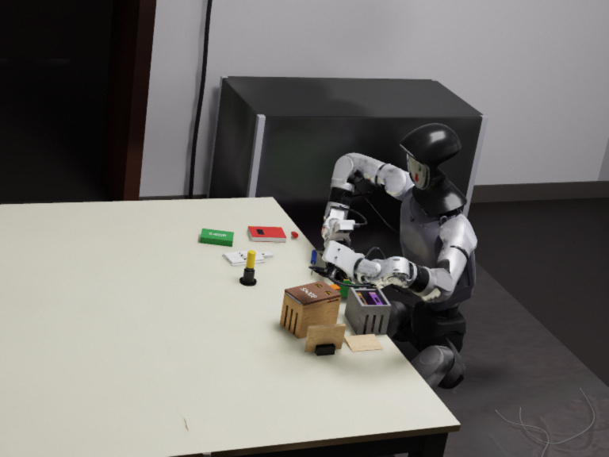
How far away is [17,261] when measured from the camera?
3007 mm

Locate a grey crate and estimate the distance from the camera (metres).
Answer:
(358,318), 2.894 metres

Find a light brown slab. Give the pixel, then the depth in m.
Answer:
[361, 343], 2.857 m

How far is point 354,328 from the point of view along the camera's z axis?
2.915 meters

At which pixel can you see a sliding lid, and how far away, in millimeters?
(242,260), 3164 millimeters

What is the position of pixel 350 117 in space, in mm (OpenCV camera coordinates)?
(178, -434, 4720)

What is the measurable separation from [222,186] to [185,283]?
199.5 centimetres

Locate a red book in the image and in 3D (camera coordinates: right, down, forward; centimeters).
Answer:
(262, 235), at (-11.4, 1.8, 330.8)

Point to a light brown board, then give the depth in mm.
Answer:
(335, 332), 2795 mm

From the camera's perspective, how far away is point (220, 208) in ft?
11.396

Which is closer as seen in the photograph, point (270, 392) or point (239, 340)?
point (270, 392)

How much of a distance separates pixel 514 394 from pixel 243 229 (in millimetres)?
1413

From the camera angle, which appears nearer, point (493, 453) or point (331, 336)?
point (331, 336)

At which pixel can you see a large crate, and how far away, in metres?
[323,305], 2.853 metres

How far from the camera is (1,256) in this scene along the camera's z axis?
3.019 meters

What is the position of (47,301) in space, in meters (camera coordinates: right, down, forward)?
(-0.603, 0.171, 2.849)

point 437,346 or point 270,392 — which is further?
point 437,346

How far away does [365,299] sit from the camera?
9.772 ft

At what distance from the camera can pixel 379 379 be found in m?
2.733

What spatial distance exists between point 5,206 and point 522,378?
6.672ft

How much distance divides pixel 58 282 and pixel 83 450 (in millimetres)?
692

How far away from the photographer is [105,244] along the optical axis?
315.9cm

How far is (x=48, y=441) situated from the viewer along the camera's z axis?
235.0cm
